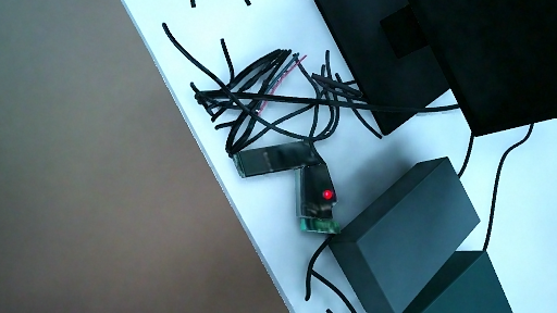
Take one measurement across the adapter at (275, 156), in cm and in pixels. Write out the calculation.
Physical size ≈ 2.9 cm
Edges: (273, 145), (278, 171)
Size in the image = sqrt((278 - 273)^2 + (171 - 145)^2) = 26 px
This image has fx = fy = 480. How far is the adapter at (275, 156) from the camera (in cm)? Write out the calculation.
Depth = focal length * physical size / size in the image = 480 * 2.9 / 26 = 53.5 cm
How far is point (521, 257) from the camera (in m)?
0.765
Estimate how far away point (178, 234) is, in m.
0.471
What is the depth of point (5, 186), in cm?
40.0
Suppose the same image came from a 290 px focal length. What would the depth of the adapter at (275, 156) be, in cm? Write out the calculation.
Depth = focal length * physical size / size in the image = 290 * 2.9 / 26 = 32.3 cm
